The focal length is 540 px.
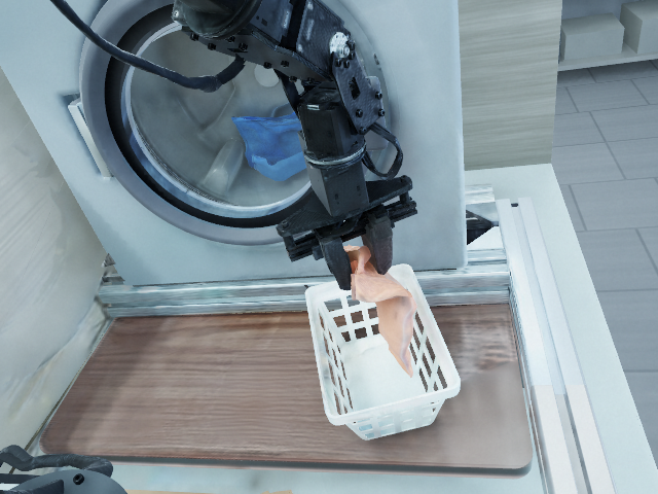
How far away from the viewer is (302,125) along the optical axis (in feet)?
1.09

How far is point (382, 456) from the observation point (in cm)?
42.2

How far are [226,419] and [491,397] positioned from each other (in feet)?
0.76

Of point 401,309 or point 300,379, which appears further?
point 300,379

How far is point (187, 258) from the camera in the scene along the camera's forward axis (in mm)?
559

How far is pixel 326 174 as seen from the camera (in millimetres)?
342

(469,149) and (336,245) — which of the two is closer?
(336,245)

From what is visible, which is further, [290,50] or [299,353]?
[299,353]

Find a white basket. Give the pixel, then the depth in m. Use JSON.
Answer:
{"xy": [369, 364], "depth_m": 0.493}

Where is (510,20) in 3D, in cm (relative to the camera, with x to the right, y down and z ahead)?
(24.3, -30.4, 71.8)

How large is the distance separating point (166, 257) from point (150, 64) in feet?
1.15

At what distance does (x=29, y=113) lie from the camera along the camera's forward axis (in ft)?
1.55

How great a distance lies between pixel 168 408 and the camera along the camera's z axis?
19.74 inches

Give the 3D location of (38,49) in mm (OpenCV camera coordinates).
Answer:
(-235, -160, 434)

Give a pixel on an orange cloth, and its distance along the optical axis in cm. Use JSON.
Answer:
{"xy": [394, 304], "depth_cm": 38.0}

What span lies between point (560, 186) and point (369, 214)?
6.418ft

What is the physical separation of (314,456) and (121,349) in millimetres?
262

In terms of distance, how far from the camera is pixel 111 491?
0.784ft

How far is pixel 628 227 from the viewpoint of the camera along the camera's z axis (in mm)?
1852
